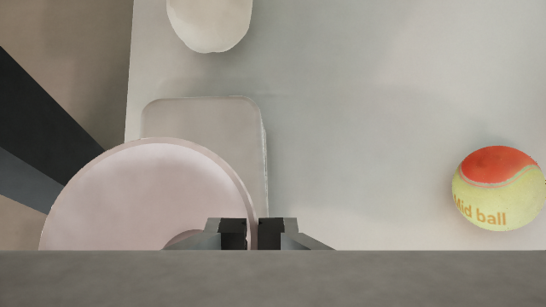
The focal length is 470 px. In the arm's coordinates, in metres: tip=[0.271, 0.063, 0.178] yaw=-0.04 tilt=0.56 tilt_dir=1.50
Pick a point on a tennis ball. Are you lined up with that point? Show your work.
Tennis ball: pixel (479, 182)
Spot straight below the gripper: (257, 265)
Offset right in the image ≈ 0.160 m
Offset up in the image ≈ 0.060 m
Image right, in the arm's axes = (cos(yaw), sin(yaw)) = (cos(-0.04), sin(-0.04)) = (0.999, -0.040)
Image up, in the arm's axes = (-sin(yaw), cos(yaw)) = (0.040, 0.999)
Move = offset right × image right + offset up × image up = 0.160 × (0.999, -0.040) + 0.060 × (0.040, 0.999) = (0.162, 0.054) m
Target = tip + move = (0.271, 0.063) + (0.162, 0.054) = (0.433, 0.117) m
Length of the move = √(0.162² + 0.054²) = 0.171 m
Lined up (within 0.02 m)? 0.171 ≥ 0.02, so no
